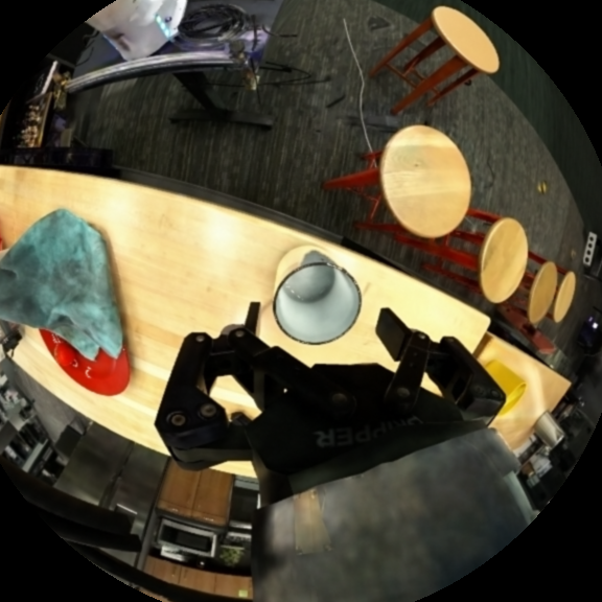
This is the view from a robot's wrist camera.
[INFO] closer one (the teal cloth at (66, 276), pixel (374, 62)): the teal cloth at (66, 276)
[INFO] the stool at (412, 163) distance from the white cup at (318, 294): 19.9 in
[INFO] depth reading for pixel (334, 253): 10.5 in
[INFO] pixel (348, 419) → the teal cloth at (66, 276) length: 15.2 in
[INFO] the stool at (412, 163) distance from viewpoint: 19.5 in
